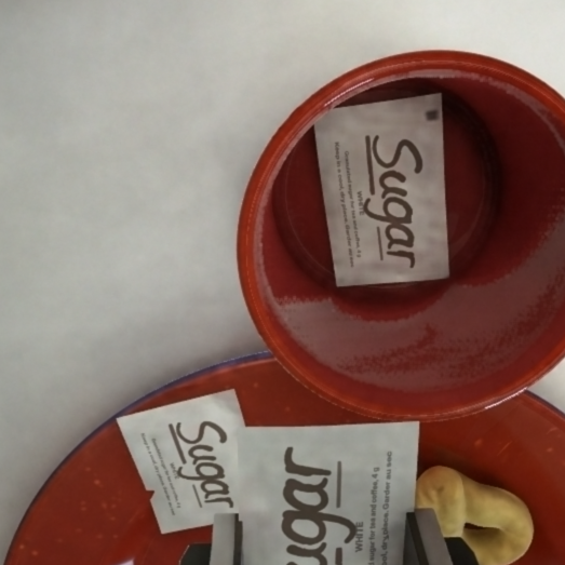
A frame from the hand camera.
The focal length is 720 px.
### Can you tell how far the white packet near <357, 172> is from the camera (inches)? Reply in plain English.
9.3 inches.

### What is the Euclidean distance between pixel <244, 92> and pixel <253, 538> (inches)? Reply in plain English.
About 5.6 inches.

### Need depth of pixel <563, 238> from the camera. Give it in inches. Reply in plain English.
Its depth is about 7.5 inches.

